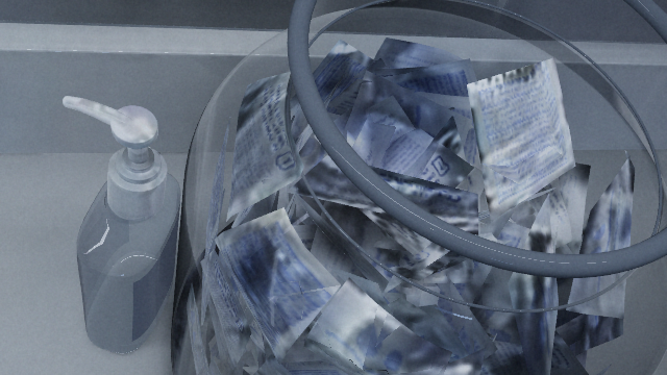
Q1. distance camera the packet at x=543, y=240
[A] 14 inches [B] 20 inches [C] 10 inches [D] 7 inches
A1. A

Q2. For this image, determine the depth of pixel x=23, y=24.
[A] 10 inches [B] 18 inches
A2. B

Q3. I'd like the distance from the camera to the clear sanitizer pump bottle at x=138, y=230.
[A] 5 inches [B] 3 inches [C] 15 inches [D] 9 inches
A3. C

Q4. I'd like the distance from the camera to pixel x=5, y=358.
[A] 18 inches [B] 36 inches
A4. A

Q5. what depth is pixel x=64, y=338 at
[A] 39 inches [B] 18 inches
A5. B

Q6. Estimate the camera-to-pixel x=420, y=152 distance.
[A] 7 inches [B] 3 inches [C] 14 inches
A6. C

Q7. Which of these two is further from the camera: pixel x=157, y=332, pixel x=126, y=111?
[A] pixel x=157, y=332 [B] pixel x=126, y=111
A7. A

